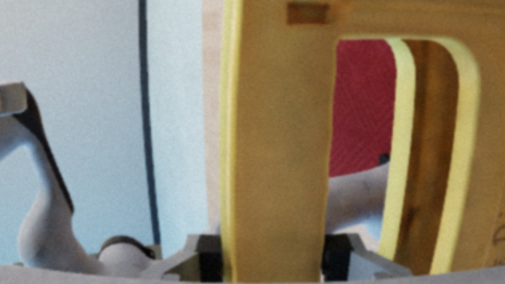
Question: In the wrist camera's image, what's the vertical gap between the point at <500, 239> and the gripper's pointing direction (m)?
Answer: down: 0.008 meters

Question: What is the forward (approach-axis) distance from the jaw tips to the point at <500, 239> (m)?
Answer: 0.008 meters

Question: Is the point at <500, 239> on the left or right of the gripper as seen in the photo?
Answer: right

